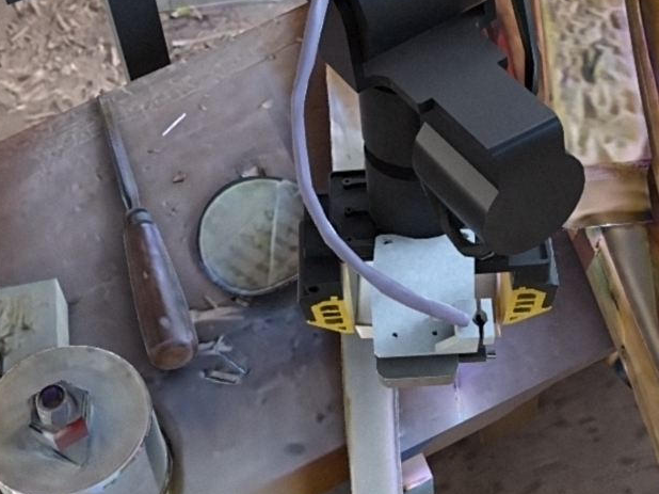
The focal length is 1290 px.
Q1. Can you tell me which is farther away, the spot at (566, 197) or the chisel at (170, 307)?
A1. The chisel at (170, 307)

Q2. How far away does the spot at (433, 291) sit from the point where this was shot?
A2. 666 mm

Q3. how far apart the chisel at (170, 307) and the spot at (414, 19)
A3. 333 mm

